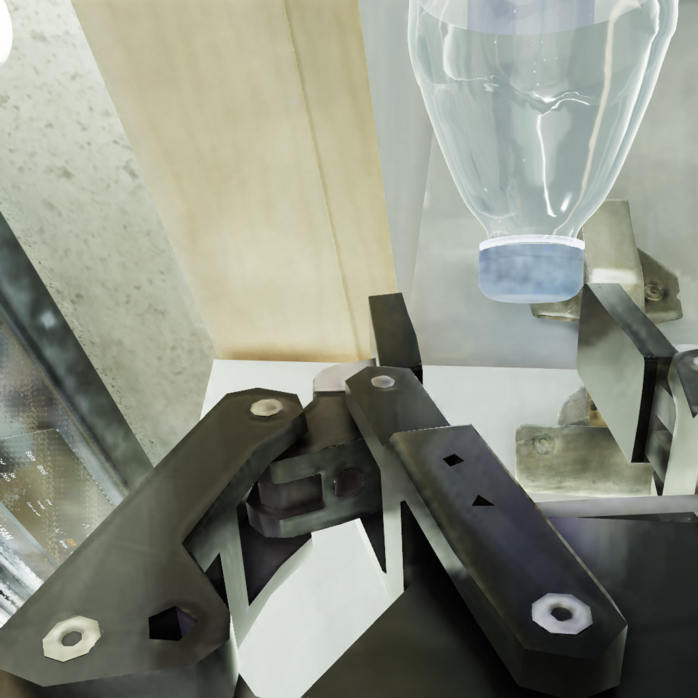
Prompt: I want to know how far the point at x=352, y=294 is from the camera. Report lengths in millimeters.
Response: It's roughly 242 mm from the lens.

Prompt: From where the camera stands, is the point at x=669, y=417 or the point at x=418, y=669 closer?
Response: I'd say the point at x=418, y=669.

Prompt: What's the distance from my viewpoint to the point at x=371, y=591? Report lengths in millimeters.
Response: Looks like 221 mm.

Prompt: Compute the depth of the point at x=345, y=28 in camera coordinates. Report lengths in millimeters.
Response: It's about 176 mm away.

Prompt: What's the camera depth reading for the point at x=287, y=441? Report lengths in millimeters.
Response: About 116 mm.

